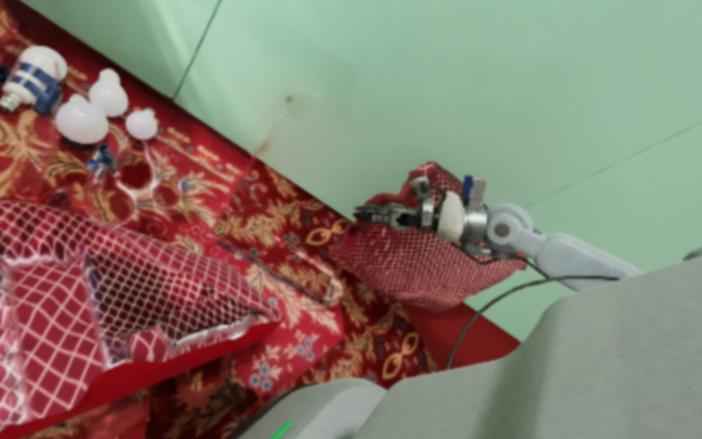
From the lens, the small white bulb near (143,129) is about 71.9 cm away.
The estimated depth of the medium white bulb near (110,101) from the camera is 68.6 cm.
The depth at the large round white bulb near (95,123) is 63.2 cm.
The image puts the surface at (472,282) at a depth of 100.4 cm.
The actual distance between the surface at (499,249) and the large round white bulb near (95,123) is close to 80.4 cm.
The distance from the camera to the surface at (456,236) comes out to 62.4 cm.
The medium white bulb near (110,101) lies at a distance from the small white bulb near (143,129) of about 7.7 cm.
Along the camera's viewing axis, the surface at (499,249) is 63.1 cm out.
